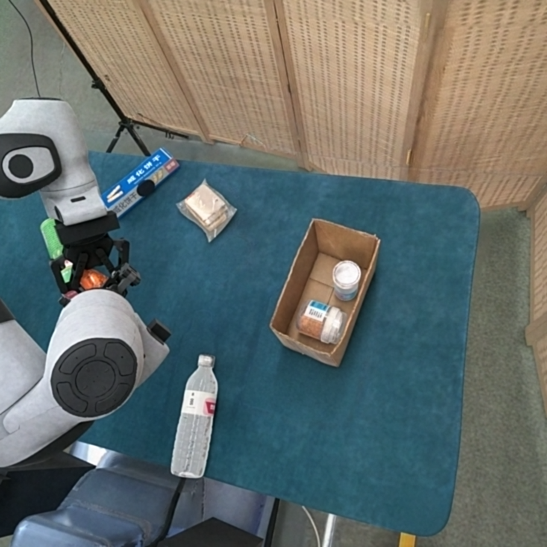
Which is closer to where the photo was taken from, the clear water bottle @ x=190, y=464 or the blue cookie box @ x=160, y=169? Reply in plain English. The clear water bottle is the nearer one.
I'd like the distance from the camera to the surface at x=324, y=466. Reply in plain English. Estimated at 81.6 cm.
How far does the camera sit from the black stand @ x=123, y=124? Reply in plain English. It's 190.3 cm away.
